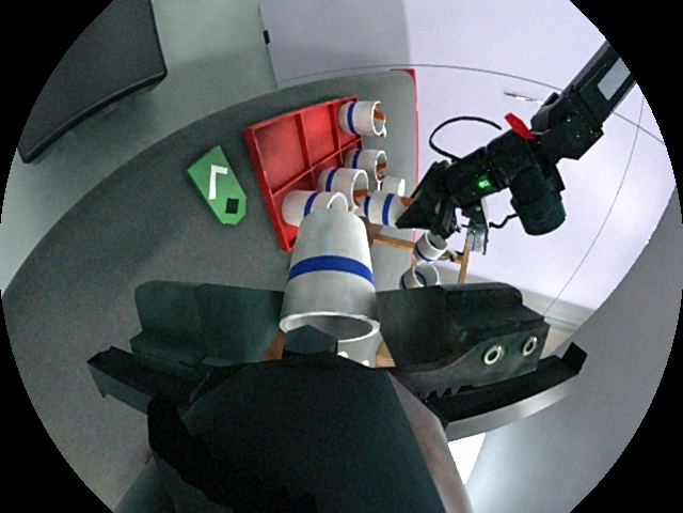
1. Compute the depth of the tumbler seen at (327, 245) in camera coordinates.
11.9 cm
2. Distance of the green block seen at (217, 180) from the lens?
18.6 cm
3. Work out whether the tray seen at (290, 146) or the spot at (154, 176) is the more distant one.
the tray seen at (290, 146)
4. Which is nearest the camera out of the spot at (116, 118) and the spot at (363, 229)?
the spot at (363, 229)
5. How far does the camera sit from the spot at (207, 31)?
60.7 cm
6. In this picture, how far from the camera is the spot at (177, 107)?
69.0 cm
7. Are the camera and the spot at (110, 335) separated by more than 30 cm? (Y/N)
N
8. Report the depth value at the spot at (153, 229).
14.8 cm
